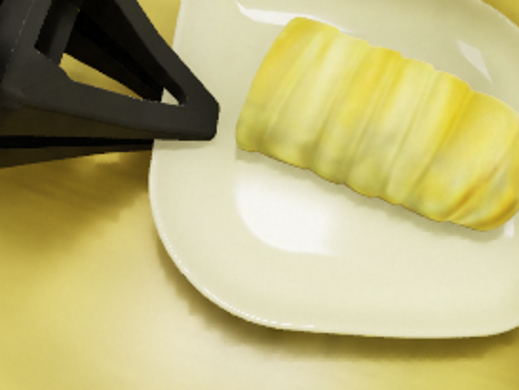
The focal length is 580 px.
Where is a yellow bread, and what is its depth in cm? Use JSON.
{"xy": [481, 149], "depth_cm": 17.0}
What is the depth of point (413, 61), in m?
0.181
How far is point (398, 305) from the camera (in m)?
0.176
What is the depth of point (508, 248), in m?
0.192
